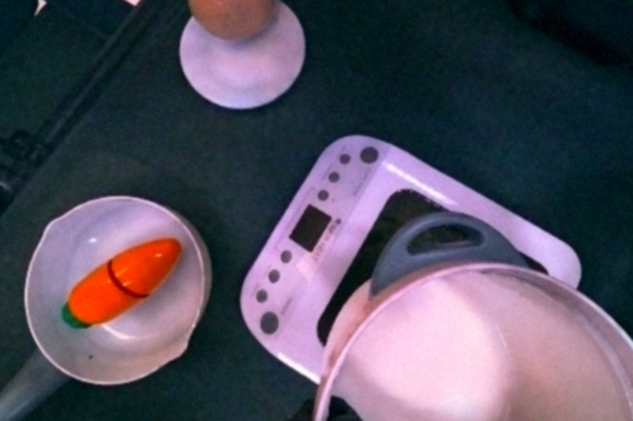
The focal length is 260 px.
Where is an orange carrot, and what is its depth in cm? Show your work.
Pixel: (92, 308)
Opposite edges: (84, 276), (115, 318)
Apparent size = √((115 - 84)² + (318 - 276)²) = 52 px
Actual size ≈ 3.3 cm
Distance from the camera = focal length · actual size / apparent size = 260 · 3.3 / 52 = 16.5 cm
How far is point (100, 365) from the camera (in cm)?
16.9
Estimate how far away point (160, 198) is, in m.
0.201
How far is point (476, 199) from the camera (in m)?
0.165
